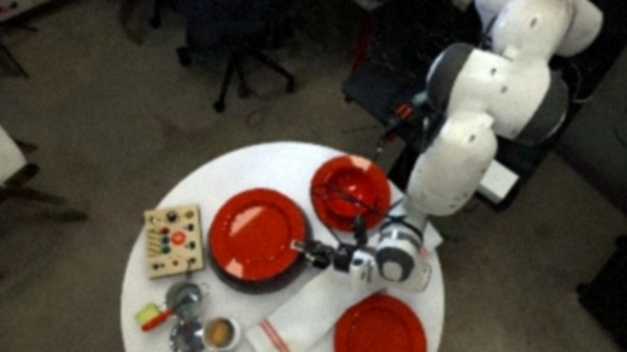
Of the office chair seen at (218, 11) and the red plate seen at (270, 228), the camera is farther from the office chair.
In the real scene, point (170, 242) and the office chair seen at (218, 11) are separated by 126.5 cm, point to point.
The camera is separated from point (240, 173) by 118.1 cm.
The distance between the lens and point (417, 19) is 127.8 cm.
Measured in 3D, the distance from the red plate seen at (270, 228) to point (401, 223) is 37.8 cm.
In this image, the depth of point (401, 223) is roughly 81.9 cm.
